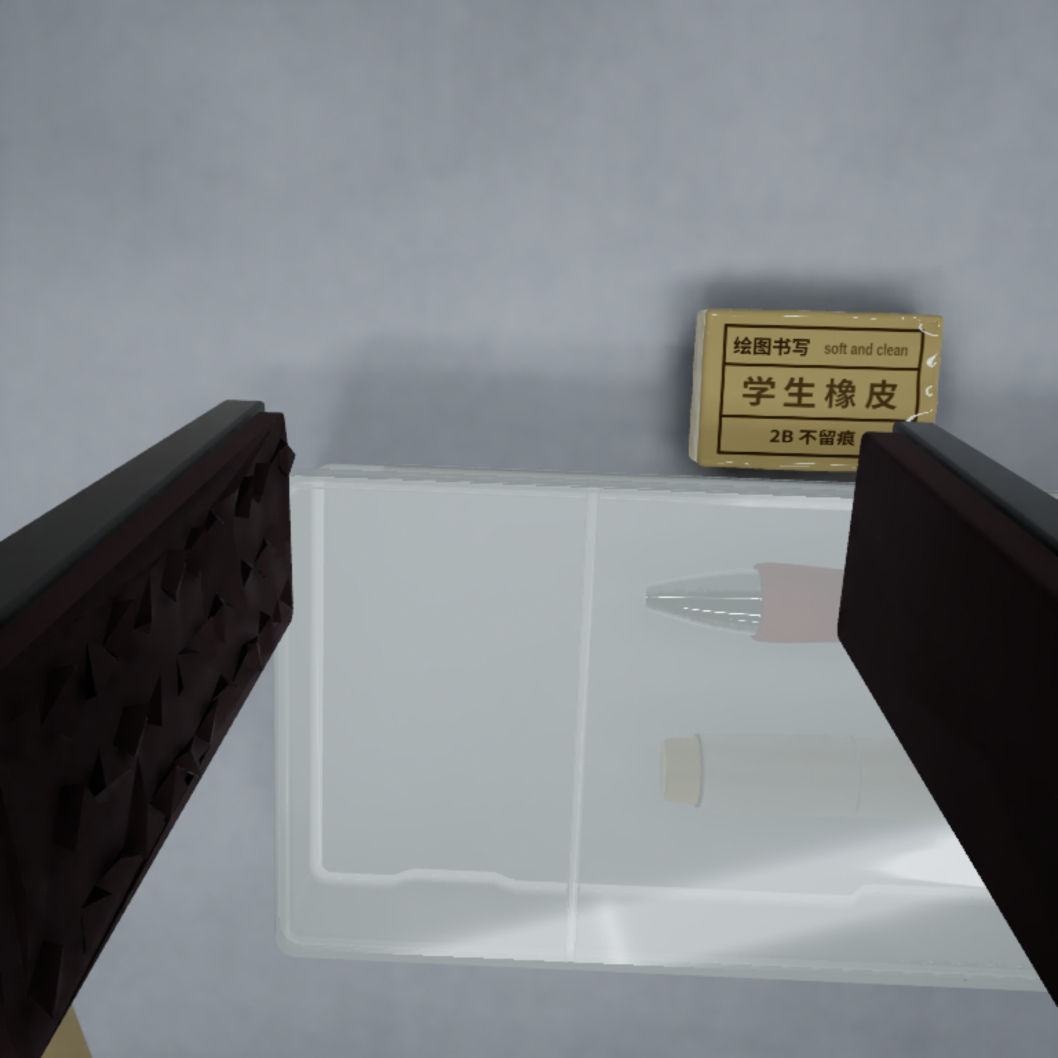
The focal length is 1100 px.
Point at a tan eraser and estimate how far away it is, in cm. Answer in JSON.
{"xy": [794, 372], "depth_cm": 15.3}
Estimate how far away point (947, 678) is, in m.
0.07
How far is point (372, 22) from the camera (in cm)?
15.6
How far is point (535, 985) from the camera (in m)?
0.18
